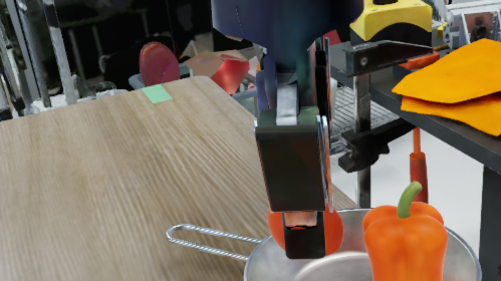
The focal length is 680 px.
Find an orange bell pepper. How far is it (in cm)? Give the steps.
Position in the image: (389, 242)
Endpoints: (368, 255), (447, 239)
Size in pixels = sqrt((447 - 368)^2 + (255 - 239)^2) = 81 px
True size: about 4.3 cm
Distance from the camera = focal length * true size / size in pixels = 680 * 4.3 / 81 = 36.1 cm
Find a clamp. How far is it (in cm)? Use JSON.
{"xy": [366, 150], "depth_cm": 73.6}
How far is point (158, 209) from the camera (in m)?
0.55
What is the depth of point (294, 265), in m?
0.45
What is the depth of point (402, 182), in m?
1.99
